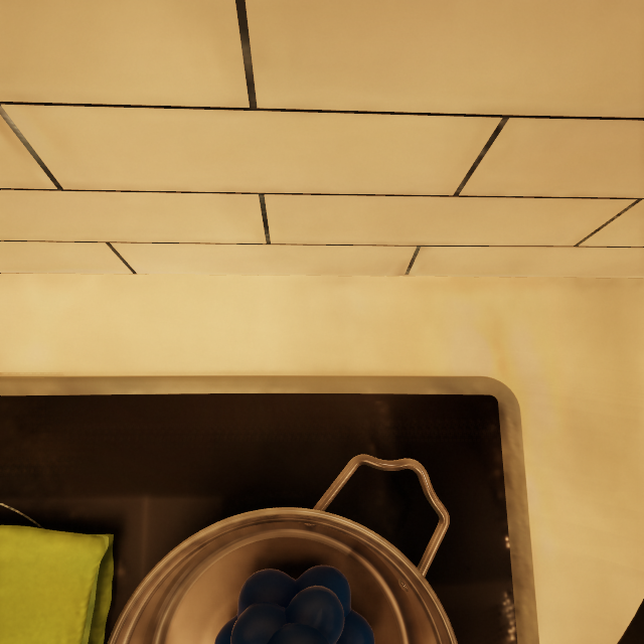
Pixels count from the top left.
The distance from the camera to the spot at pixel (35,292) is 8.3 inches.
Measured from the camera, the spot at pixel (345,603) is 6.9 inches away.
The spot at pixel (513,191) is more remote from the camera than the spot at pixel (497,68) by 1.9 inches.
